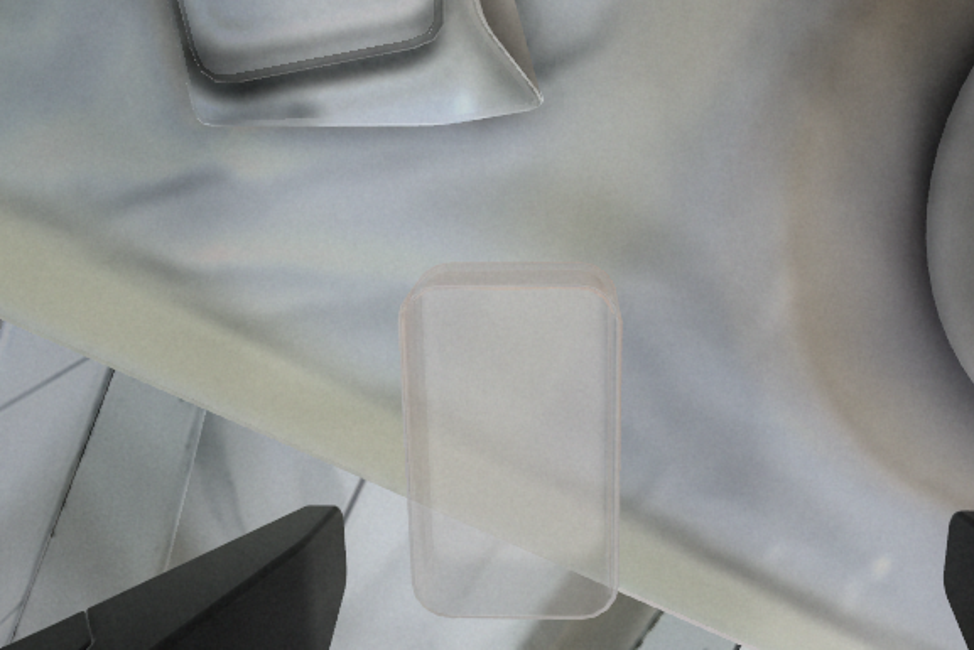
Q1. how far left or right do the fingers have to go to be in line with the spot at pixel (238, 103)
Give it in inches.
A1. That's 2 in to the left.

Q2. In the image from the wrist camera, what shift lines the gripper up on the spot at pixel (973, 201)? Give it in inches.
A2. Move 2 in to the right and 2 in up.

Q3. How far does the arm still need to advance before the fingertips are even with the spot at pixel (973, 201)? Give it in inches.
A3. Roughly 1 in.

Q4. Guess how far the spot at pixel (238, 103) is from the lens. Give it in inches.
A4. It's roughly 5 in from the lens.

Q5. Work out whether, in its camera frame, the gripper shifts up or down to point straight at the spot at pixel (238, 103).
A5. Go up to aim at the spot at pixel (238, 103).

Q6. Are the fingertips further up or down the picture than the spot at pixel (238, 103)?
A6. The fingertips are further down in the picture.

